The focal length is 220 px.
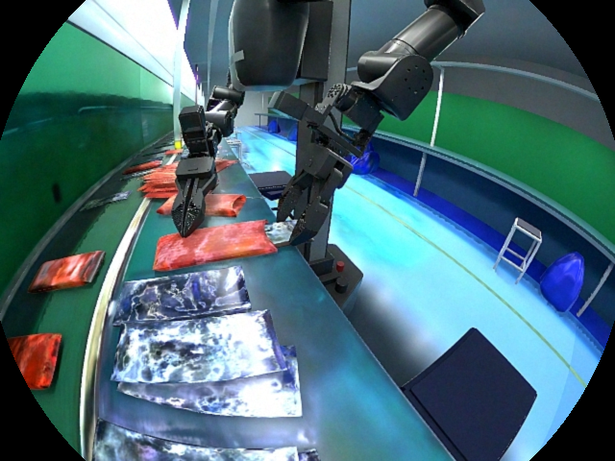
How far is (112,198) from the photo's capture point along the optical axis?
51.0 cm

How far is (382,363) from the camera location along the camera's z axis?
848mm

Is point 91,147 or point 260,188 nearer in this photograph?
point 91,147

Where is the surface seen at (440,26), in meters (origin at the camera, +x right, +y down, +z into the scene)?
(0.218, -0.335, 0.201)

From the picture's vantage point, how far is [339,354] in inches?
8.23

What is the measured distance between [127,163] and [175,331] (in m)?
1.251

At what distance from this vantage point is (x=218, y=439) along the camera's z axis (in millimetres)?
118

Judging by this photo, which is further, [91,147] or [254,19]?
[91,147]

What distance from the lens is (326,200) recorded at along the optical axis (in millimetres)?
331

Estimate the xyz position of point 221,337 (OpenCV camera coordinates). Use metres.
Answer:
(-0.091, 0.113, 0.202)

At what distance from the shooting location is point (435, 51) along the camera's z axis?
0.767 ft

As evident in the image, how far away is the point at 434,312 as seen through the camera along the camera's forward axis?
3.611ft

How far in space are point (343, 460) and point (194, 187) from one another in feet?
1.489

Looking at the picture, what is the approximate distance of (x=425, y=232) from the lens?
1915 millimetres

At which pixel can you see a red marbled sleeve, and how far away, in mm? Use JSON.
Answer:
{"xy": [258, 244], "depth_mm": 341}

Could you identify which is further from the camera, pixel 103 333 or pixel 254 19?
pixel 254 19

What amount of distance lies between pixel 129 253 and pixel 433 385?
0.704 m

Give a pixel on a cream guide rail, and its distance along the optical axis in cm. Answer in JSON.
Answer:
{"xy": [116, 267], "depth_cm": 26.9}

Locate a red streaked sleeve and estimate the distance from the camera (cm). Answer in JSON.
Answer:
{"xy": [62, 269], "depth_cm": 22.0}

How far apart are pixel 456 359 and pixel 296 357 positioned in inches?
19.70
